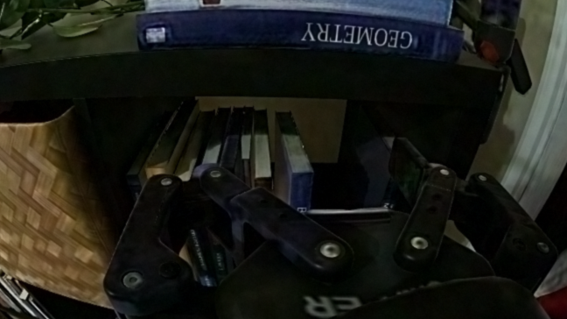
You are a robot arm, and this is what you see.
Prompt: Measure how far the blue geometry book at column 331, row 32 is from the gripper's fingertips.
Response: approx 87 mm

Prompt: What translation, sideways and vertical only, points the jaws at the spot at pixel column 4, row 146?
Response: Adjust 289 mm to the left and 24 mm down.

Prompt: Which sits nearest the claw tips: the spot at pixel column 51, row 86 or the spot at pixel column 302, row 202?
Response: Nearer: the spot at pixel column 302, row 202

Prompt: distance from camera to the book at column 262, row 132?
Response: 390 mm from the camera.

Prompt: How far should you strafe to line up with the book at column 262, row 132?
Response: It's 33 mm to the left.

Prompt: how much further forward from fingertips to the spot at pixel column 4, row 146
Response: The spot at pixel column 4, row 146 is 44 mm ahead.

